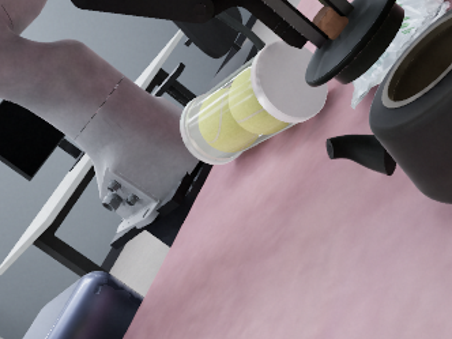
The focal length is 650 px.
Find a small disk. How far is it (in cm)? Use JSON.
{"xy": [358, 49], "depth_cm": 25.8}
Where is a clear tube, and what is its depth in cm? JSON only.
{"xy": [263, 87], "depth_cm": 54.5}
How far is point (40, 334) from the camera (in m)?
0.831
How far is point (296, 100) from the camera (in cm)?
55.8
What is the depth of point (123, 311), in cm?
83.0
